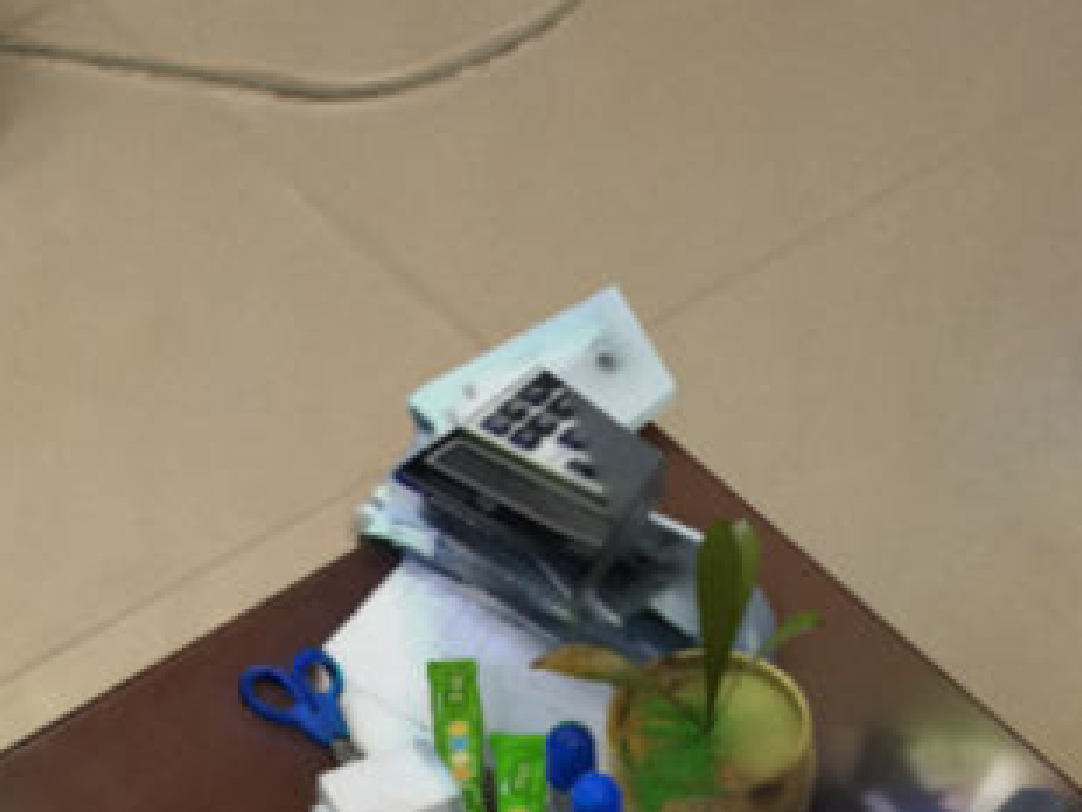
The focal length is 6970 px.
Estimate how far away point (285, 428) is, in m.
5.24
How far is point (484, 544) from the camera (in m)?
3.98
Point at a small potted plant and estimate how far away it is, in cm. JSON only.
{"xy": [695, 782], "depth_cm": 382.8}
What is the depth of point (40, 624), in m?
5.11
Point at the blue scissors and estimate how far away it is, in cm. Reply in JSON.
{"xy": [323, 726], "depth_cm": 394.5}
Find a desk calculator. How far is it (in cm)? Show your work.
Location: (544, 449)
Edge pixels: (455, 425), (623, 547)
Apparent span = sqrt((623 - 455)^2 + (547 - 425)^2) = 208 px
Physical span ≈ 12.3 cm
Distance from the camera = focal length * physical span / apparent span = 6970 * 12.3 / 208 = 412.2 cm
